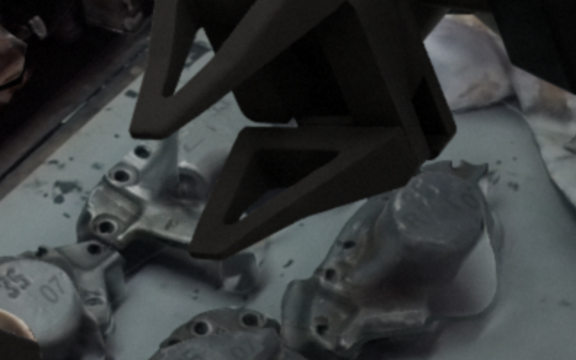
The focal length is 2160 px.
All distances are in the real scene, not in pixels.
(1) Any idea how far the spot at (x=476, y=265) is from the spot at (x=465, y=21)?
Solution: 151 mm
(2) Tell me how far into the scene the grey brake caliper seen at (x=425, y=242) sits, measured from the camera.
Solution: 880 mm
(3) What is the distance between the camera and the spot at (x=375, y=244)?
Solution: 902 mm
